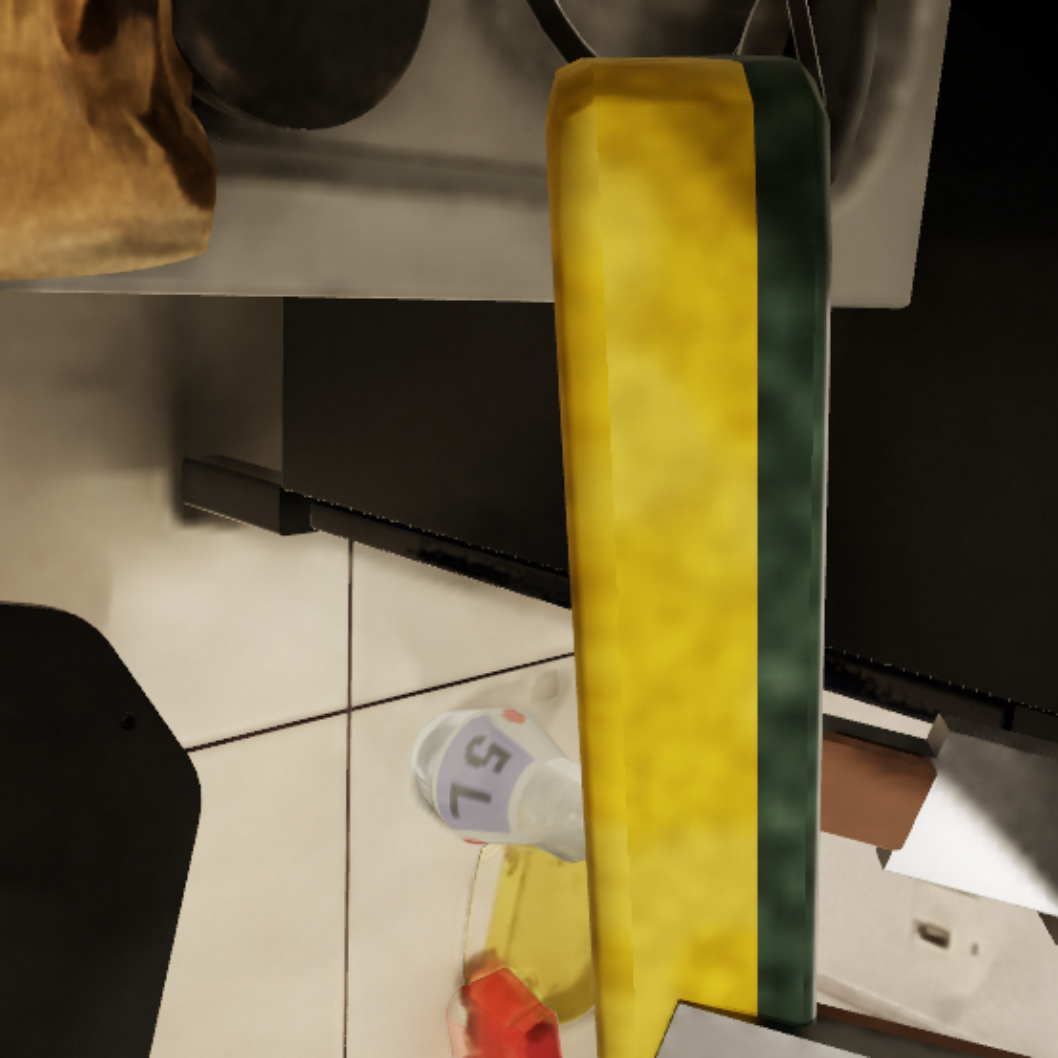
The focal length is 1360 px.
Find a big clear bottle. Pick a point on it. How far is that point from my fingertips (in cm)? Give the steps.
Where the fingertips would meet: pixel (554, 541), depth ~ 8.6 cm
Big clear bottle: pixel (479, 771), depth ~ 142.3 cm
Ahead = object depth - fingertip depth = 142.3 - 8.6 = 133.7 cm
Right of the fingertips ~ -7.2 cm
Down from the fingertips ~ 17.2 cm
Total distance = sqrt(ahead**2 + right**2 + down**2) = sqrt(133.7**2 + (-7.2)**2 + 17.2**2) = 135.0 cm
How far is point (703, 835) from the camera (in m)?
0.125
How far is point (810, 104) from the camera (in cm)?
10.3
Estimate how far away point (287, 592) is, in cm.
135.5
